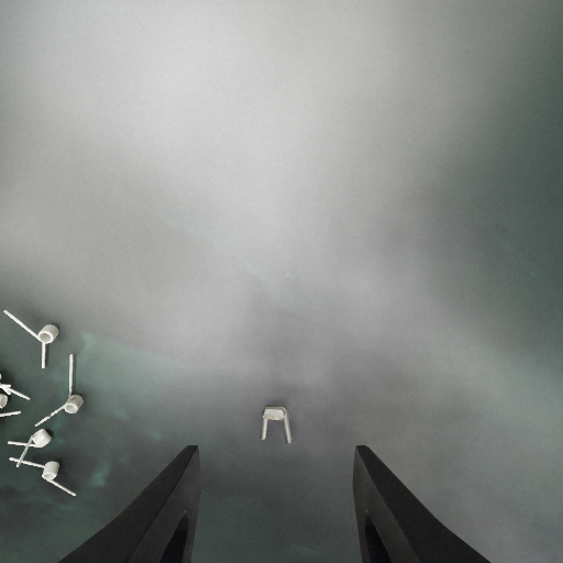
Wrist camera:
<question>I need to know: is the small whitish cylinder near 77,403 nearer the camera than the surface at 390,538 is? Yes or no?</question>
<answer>no</answer>
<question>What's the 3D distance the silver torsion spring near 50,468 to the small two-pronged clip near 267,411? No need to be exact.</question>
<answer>Just about 8 cm.</answer>
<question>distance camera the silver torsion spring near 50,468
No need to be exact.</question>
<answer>Depth: 14 cm.</answer>
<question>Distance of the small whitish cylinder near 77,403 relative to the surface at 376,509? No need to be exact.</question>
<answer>10 cm or so.</answer>
